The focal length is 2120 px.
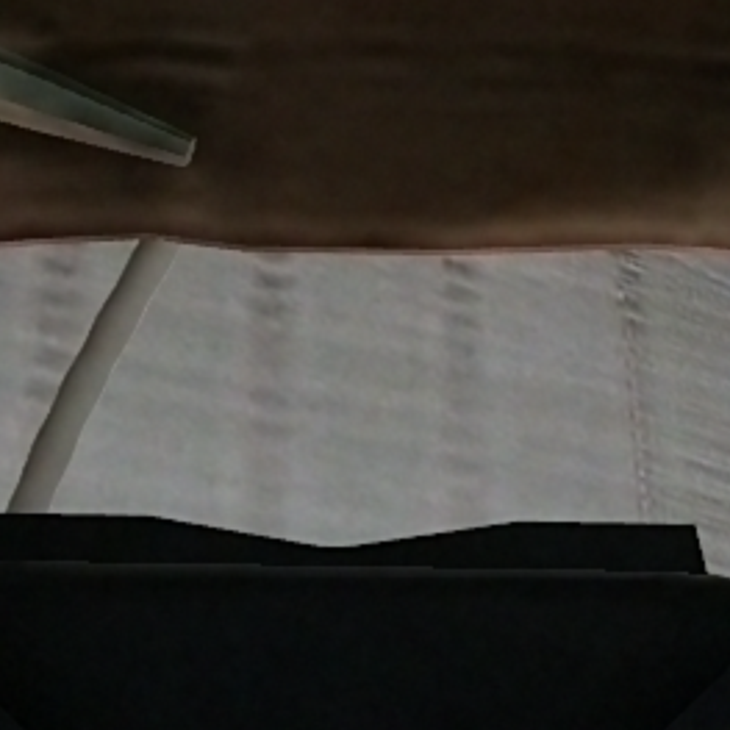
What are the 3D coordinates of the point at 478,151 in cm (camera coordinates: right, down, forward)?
(1.1, -2.1, 20.9)

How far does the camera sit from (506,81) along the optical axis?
21.2cm

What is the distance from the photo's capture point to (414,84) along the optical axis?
21.2 cm

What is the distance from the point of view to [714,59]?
0.21m

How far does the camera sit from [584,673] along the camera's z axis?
8.2 cm

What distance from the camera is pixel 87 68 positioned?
0.21 metres

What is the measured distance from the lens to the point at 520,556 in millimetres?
90

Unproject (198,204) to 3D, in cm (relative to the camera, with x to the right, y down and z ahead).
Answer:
(-1.6, -1.6, 20.5)

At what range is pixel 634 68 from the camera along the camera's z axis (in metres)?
0.21

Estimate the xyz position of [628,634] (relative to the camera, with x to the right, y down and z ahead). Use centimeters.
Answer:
(1.0, 1.0, 8.4)

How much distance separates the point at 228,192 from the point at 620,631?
127 millimetres

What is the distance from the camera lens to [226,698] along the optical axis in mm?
80

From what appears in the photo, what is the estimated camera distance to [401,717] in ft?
0.26
